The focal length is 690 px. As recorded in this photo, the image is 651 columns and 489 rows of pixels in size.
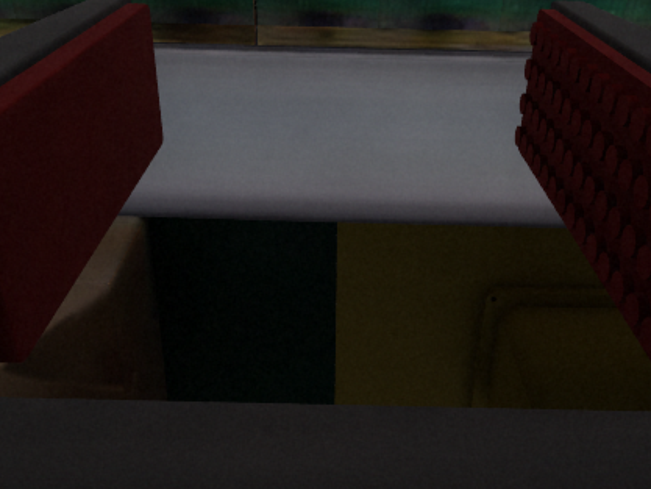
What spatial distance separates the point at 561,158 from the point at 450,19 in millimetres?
99

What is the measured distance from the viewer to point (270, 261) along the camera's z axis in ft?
3.504

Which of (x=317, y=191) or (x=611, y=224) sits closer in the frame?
(x=611, y=224)

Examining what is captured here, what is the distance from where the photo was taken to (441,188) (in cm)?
19.3

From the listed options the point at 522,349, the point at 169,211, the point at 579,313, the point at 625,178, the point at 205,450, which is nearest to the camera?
the point at 205,450

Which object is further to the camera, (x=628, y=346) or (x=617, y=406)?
(x=628, y=346)

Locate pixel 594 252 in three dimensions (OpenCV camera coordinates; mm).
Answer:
(29, 1, 74)

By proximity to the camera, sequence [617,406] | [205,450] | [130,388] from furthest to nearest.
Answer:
1. [130,388]
2. [617,406]
3. [205,450]

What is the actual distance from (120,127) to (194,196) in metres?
0.110

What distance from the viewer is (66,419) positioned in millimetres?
24

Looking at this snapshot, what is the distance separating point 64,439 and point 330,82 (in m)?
0.162

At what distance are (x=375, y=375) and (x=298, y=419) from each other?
807mm

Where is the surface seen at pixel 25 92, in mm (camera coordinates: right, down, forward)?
(-26, -13, 60)

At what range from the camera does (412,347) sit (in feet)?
2.605

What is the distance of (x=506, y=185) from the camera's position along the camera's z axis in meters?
0.192

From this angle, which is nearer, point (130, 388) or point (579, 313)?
point (579, 313)

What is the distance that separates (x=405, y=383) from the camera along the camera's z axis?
2.690 feet

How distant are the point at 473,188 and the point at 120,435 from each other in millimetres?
178

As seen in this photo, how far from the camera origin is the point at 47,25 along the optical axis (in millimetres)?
80

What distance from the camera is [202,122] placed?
184 mm

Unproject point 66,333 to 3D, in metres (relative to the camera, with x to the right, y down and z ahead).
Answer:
(-0.337, 0.116, 0.895)

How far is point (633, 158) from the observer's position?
0.219ft

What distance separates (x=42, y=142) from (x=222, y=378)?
1154 mm
